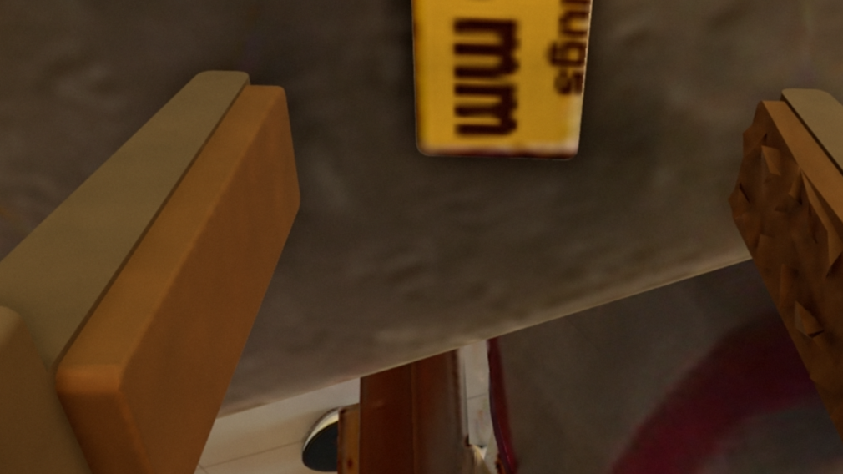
Which one are the fingertips closer to: pixel 631,464 or pixel 656,2? Format: JSON
Answer: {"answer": "pixel 656,2"}
Determine the axial distance between the fingertips and pixel 406,173. Give it in cm. Round it. Format: JSON
Answer: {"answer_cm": 2}
aligned with pixel 406,173 within 4 centimeters? Format: JSON
Answer: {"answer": true}
